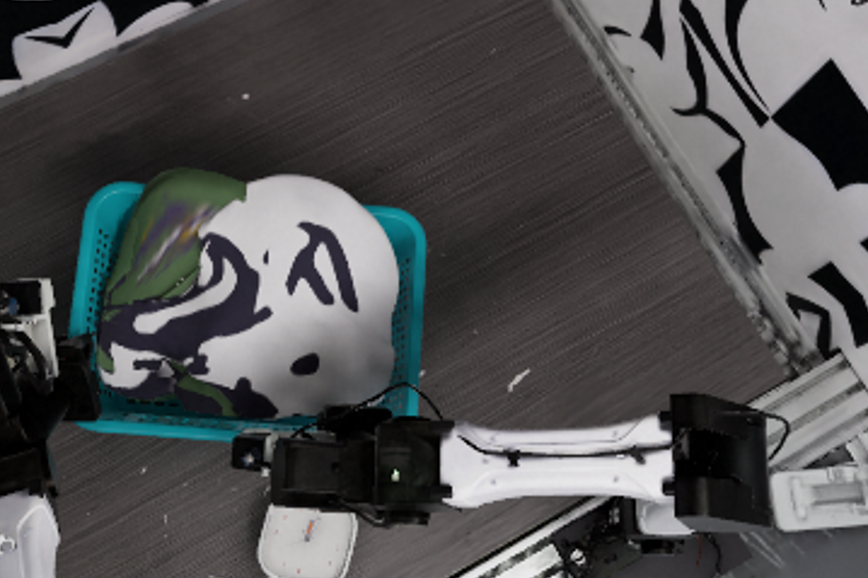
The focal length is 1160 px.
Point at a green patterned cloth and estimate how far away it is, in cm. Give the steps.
Position in the image: (155, 233)
Edges: (127, 302), (208, 172)
Size in the image = √((208 − 127)² + (302 − 172)²) = 153 px
Real size ≈ 15.8 cm
Distance from the camera = focal length × real size ÷ size in the image = 1160 × 15.8 ÷ 153 = 119.8 cm
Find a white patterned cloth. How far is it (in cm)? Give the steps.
Position in the image: (325, 298)
Edges: (246, 201), (246, 418)
Size in the image = 418 − 201 = 217 px
Real size ≈ 22.0 cm
Distance from the camera = focal length × real size ÷ size in the image = 1160 × 22.0 ÷ 217 = 117.6 cm
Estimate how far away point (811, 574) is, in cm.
128.7
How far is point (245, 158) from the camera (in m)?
1.34
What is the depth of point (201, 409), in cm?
117.1
